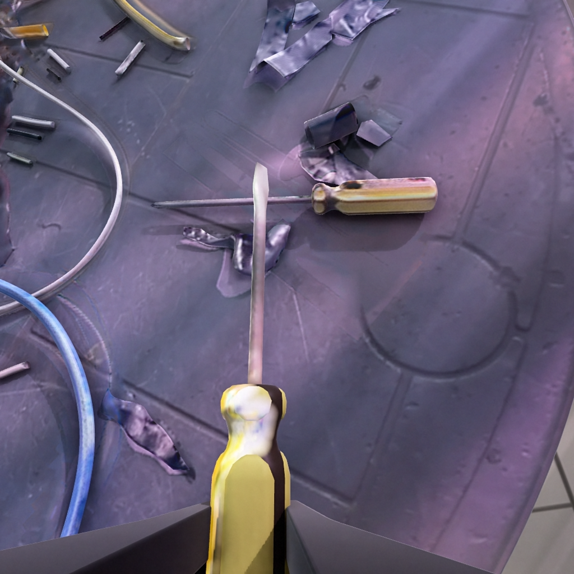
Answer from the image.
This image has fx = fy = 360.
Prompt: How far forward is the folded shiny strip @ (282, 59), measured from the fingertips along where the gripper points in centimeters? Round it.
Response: About 14 cm.

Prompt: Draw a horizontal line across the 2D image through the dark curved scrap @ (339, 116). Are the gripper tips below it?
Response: Yes.

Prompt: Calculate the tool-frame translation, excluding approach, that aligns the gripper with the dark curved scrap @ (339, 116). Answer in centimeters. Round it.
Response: Right: 4 cm; up: 17 cm.

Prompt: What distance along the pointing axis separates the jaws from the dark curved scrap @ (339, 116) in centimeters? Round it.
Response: About 11 cm.

